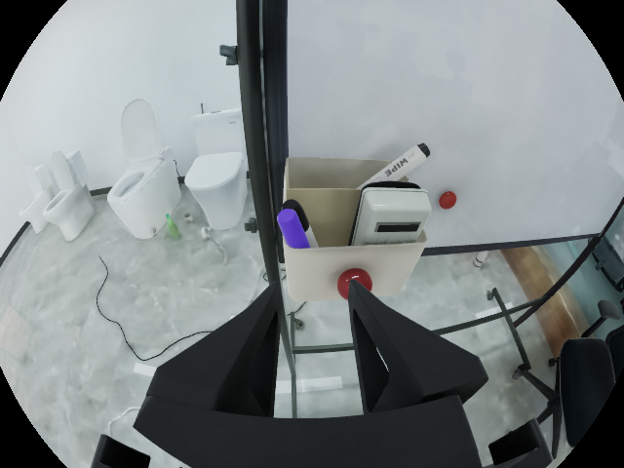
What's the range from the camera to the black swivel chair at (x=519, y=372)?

About 743 mm.

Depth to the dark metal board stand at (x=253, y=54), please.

Roughly 147 mm from the viewpoint.

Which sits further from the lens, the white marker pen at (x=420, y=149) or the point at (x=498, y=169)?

The point at (x=498, y=169) lies farther out.

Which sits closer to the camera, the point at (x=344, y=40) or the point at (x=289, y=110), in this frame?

The point at (x=344, y=40) sits closer.

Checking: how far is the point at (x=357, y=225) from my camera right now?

Depth: 195 mm.

